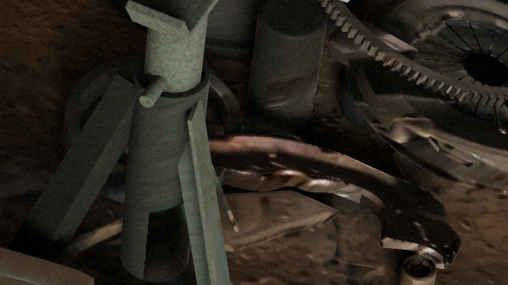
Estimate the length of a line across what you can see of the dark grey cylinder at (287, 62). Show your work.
True size ≈ 5.5 cm
Edge pixels: (252, 57), (319, 67)
Size in pixels = √((319 - 252)² + (67 - 57)²) = 68 px
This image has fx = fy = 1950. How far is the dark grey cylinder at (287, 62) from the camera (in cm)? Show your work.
Depth = focal length · true size / size in pixels = 1950 · 5.5 / 68 = 157.7 cm
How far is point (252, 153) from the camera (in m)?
1.536
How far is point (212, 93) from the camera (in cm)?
161.3
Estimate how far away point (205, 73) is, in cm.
129.2
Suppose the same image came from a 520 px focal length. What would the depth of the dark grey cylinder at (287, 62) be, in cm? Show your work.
Depth = focal length · true size / size in pixels = 520 · 5.5 / 68 = 42.1 cm
